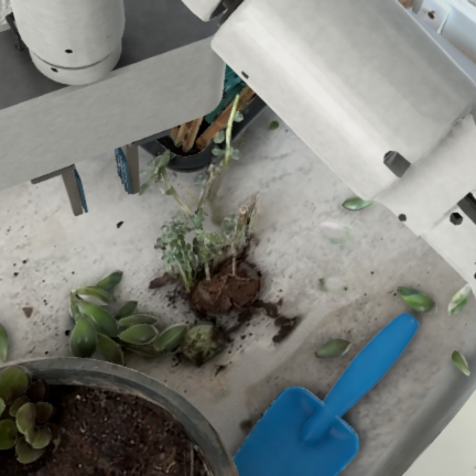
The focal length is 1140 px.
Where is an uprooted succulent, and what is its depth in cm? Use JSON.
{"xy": [212, 293], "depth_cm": 88.2}
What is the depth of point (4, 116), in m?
0.566
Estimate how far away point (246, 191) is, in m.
0.943
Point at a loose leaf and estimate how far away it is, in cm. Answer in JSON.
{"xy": [335, 344], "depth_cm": 90.2}
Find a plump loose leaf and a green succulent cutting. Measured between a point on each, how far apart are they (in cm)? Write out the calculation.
Plump loose leaf: at (413, 298), depth: about 92.3 cm
Green succulent cutting: at (195, 349), depth: about 88.1 cm
Gap across the image: about 17.3 cm
Depth gap = 92.3 - 88.1 = 4.2 cm
Distance = sqrt(gap across the image^2 + depth gap^2) = sqrt(17.3^2 + 4.2^2) = 17.8 cm
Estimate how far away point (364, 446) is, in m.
0.881
